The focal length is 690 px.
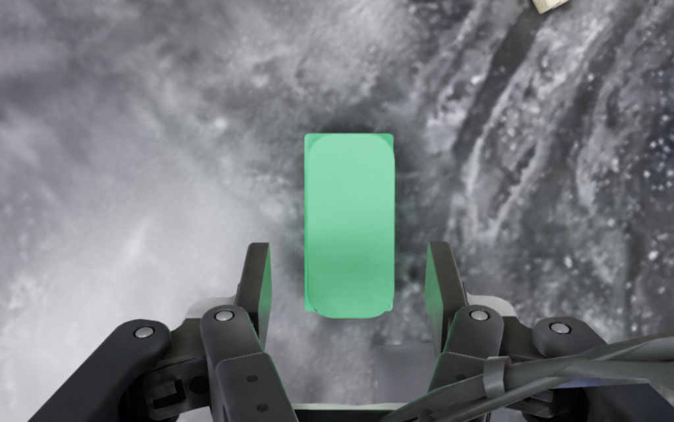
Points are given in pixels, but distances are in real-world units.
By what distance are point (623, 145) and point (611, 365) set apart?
173mm

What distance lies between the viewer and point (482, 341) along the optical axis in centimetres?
15.7

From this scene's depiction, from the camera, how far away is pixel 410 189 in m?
0.262

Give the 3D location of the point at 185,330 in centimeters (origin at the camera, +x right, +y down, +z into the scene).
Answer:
(-3.8, 3.0, 17.1)

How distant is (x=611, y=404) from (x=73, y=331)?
7.81 inches

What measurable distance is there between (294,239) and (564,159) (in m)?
0.107

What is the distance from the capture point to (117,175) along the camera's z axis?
0.260 m

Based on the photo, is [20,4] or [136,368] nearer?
[136,368]

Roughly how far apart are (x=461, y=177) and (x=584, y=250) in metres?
0.055

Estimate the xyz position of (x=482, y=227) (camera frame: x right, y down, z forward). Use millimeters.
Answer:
(56, 6, 263)

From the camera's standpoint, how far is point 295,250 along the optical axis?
26.2 cm

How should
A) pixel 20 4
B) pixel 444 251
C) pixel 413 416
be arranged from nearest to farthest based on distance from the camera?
1. pixel 413 416
2. pixel 444 251
3. pixel 20 4

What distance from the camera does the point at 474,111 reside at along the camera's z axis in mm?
261

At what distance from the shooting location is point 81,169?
0.852ft

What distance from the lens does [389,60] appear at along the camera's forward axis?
0.853 ft

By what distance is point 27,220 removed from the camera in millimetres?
260

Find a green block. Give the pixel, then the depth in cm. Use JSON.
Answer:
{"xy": [345, 163], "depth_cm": 22.3}

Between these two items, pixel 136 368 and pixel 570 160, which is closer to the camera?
pixel 136 368
